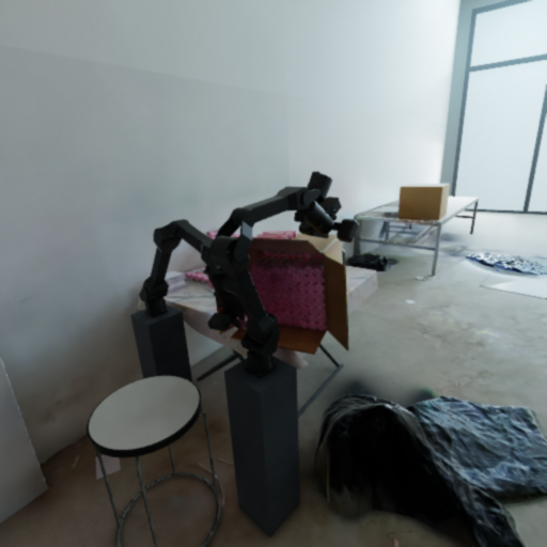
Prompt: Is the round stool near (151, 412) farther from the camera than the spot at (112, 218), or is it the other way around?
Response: the spot at (112, 218)

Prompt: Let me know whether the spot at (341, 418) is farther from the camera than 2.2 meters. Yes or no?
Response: no

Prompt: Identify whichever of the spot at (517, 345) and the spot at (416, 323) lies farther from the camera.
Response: the spot at (416, 323)

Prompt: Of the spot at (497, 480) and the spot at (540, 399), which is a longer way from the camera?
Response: the spot at (540, 399)

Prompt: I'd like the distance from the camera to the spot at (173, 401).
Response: 0.96 meters

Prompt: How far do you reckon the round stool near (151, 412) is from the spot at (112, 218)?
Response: 0.81 meters

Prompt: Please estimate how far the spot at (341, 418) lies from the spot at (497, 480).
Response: 0.58 meters

